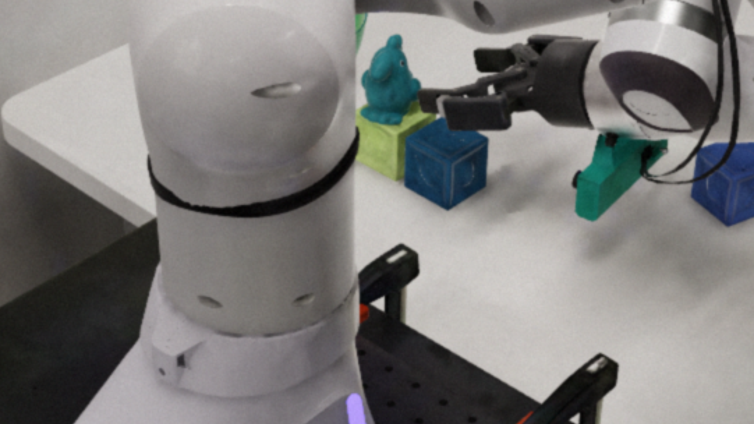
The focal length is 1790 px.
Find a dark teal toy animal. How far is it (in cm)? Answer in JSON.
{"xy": [399, 82], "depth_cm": 159.2}
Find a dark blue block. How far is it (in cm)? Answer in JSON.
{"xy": [435, 173], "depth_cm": 158.8}
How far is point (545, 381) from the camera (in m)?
1.421
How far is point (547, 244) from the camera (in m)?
1.564
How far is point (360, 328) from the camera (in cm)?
129.7
